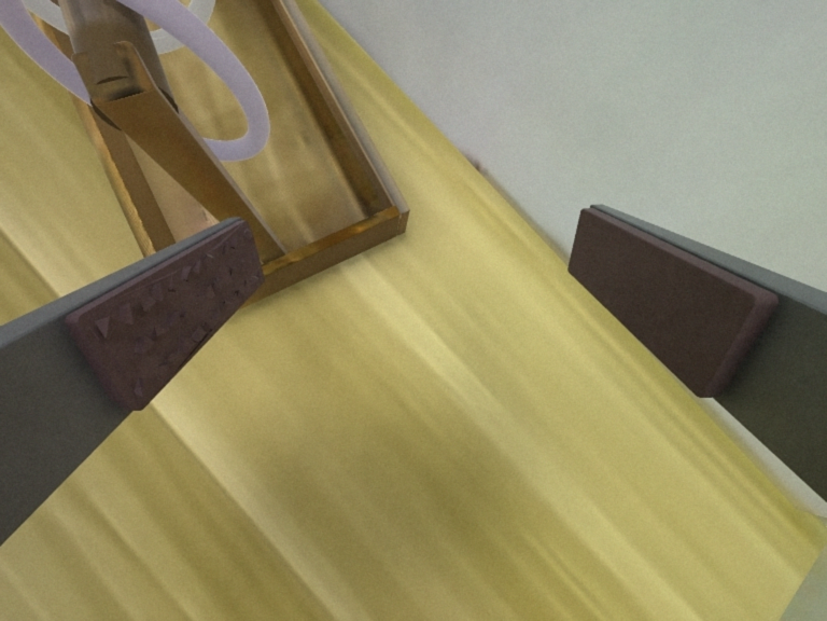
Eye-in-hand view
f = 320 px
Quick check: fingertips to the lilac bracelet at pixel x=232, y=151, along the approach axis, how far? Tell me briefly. Roughly 0.054 metres.
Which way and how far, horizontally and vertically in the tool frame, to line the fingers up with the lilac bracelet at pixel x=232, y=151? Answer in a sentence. The sideways and vertical offset from the gripper's axis to the lilac bracelet at pixel x=232, y=151 is 0.075 metres to the left and 0.022 metres up.
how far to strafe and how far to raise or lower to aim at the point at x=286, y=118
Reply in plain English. 0.094 metres to the left and 0.035 metres up, then it's aligned.
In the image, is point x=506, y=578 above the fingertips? No.
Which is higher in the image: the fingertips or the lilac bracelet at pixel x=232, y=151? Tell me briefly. In the image, the lilac bracelet at pixel x=232, y=151 appears higher than the fingertips.
